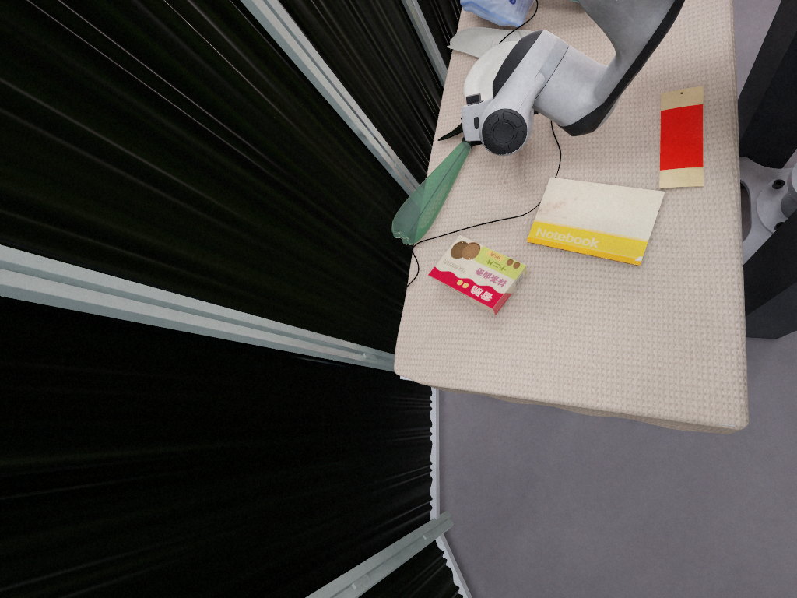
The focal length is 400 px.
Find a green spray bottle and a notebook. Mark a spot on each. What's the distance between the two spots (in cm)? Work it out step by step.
Green spray bottle: at (430, 201), depth ≈ 90.8 cm
Notebook: at (604, 225), depth ≈ 78.6 cm
Offset in the image plane ≈ 34.3 cm
Depth offset = 90.8 - 78.6 = 12.2 cm
Total distance = √(offset in the image plane² + depth offset²) = √(34.3² + 12.2²) = 36.4 cm
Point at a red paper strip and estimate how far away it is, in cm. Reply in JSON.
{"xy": [683, 144], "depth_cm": 76.6}
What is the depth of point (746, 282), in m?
1.023
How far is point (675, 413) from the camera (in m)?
0.668
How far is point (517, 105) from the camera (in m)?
0.593
